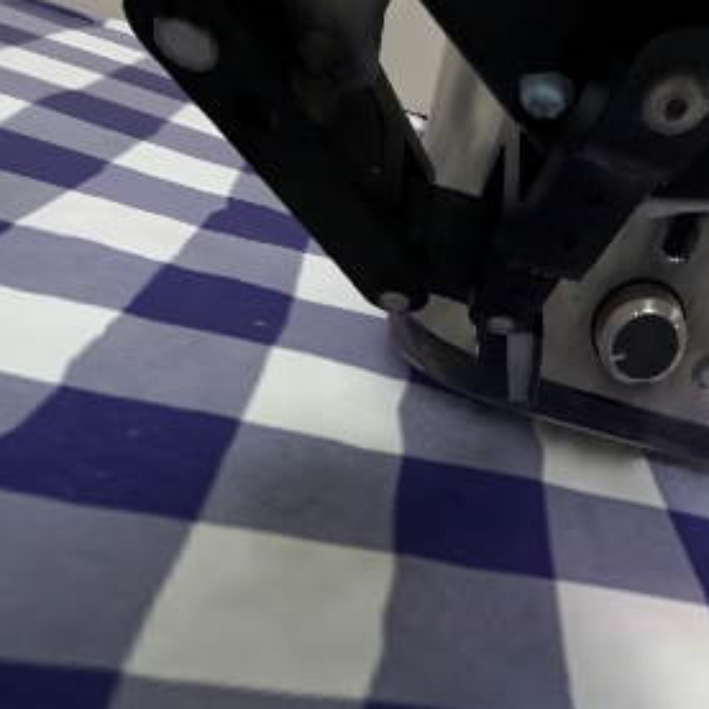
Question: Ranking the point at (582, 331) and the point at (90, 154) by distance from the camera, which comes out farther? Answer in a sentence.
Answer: Of the point at (582, 331) and the point at (90, 154), the one farther from the camera is the point at (90, 154).

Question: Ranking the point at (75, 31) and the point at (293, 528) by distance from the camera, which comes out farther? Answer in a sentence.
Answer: Of the point at (75, 31) and the point at (293, 528), the one farther from the camera is the point at (75, 31).

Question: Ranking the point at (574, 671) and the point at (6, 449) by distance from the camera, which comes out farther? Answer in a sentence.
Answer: Of the point at (574, 671) and the point at (6, 449), the one farther from the camera is the point at (6, 449).

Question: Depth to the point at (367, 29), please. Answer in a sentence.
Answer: From the lens, the point at (367, 29) is about 0.083 m away.

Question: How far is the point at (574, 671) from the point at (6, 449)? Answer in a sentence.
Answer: The Euclidean distance from the point at (574, 671) to the point at (6, 449) measures 0.133 m.

